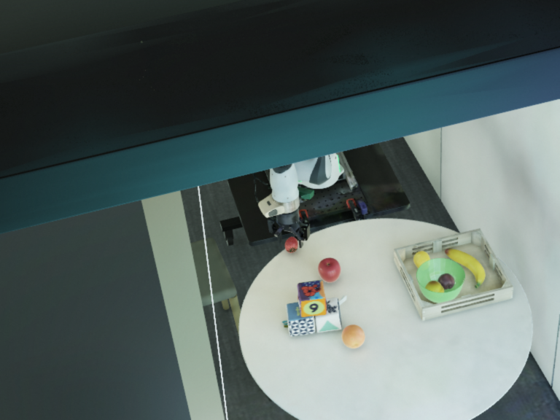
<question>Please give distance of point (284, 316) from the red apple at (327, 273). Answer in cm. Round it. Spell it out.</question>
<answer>Twenty centimetres</answer>
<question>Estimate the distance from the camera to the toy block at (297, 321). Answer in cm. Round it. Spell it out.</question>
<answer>Three hundred forty-five centimetres</answer>
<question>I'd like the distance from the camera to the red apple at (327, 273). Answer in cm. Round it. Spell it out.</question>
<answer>Three hundred sixty centimetres</answer>
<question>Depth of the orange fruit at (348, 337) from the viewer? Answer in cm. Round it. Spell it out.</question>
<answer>Three hundred forty centimetres</answer>
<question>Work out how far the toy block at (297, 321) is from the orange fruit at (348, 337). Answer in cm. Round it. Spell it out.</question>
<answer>Seventeen centimetres</answer>
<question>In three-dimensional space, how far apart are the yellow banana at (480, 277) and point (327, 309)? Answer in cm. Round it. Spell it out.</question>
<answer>Fifty-two centimetres</answer>
